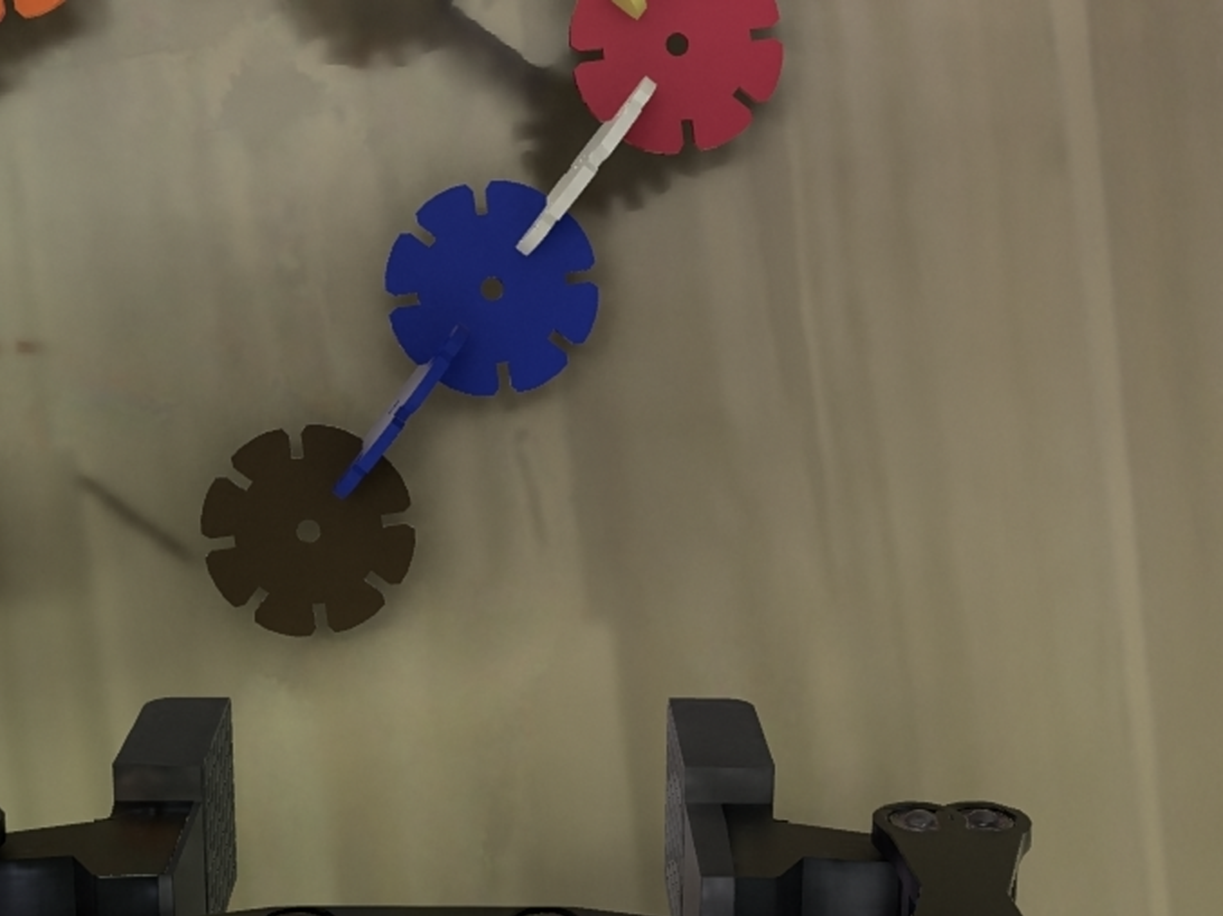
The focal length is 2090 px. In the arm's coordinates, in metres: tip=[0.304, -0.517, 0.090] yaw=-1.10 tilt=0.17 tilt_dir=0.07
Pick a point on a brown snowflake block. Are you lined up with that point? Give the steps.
Brown snowflake block: pixel (250, 514)
Where the gripper would land: (409, 603)
Offset right in the image ≈ -0.024 m
Offset up in the image ≈ 0.016 m
Image right, in the arm's axes = (cos(yaw), sin(yaw)) = (cos(-1.10), sin(-1.10)) = (0.454, -0.891)
Image up, in the arm's axes = (-sin(yaw), cos(yaw)) = (0.891, 0.454)
Move = offset right * image right + offset up * image up = -0.024 * (0.454, -0.891) + 0.016 * (0.891, 0.454) = (0.003, 0.029) m
New position = tip + move = (0.304, -0.517) + (0.003, 0.029) = (0.307, -0.488) m
Distance to move = sqrt(0.003^2 + 0.029^2) = 0.029 m
Lined up (within 0.02 m)? 0.029 >= 0.02, so no
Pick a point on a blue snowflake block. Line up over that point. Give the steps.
Blue snowflake block: pixel (481, 246)
Where the gripper would land: (409, 603)
Offset right in the image ≈ 0.010 m
Offset up in the image ≈ 0.057 m
Image right, in the arm's axes = (cos(yaw), sin(yaw)) = (cos(-1.10), sin(-1.10)) = (0.454, -0.891)
Image up, in the arm's axes = (-sin(yaw), cos(yaw)) = (0.891, 0.454)
Move = offset right * image right + offset up * image up = 0.010 * (0.454, -0.891) + 0.057 * (0.891, 0.454) = (0.055, 0.017) m
New position = tip + move = (0.304, -0.517) + (0.055, 0.017) = (0.359, -0.500) m
Distance to move = sqrt(0.055^2 + 0.017^2) = 0.058 m
Already lined up (within 0.02 m)? 0.058 >= 0.02, so no
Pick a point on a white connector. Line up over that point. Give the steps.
White connector: pixel (533, 235)
Where the gripper would land: (409, 603)
Offset right in the image ≈ 0.017 m
Offset up in the image ≈ 0.058 m
Image right, in the arm's axes = (cos(yaw), sin(yaw)) = (cos(-1.10), sin(-1.10)) = (0.454, -0.891)
Image up, in the arm's axes = (-sin(yaw), cos(yaw)) = (0.891, 0.454)
Move = offset right * image right + offset up * image up = 0.017 * (0.454, -0.891) + 0.058 * (0.891, 0.454) = (0.059, 0.011) m
New position = tip + move = (0.304, -0.517) + (0.059, 0.011) = (0.363, -0.506) m
Distance to move = sqrt(0.059^2 + 0.011^2) = 0.060 m
Already lined up (within 0.02 m)? 0.060 >= 0.02, so no
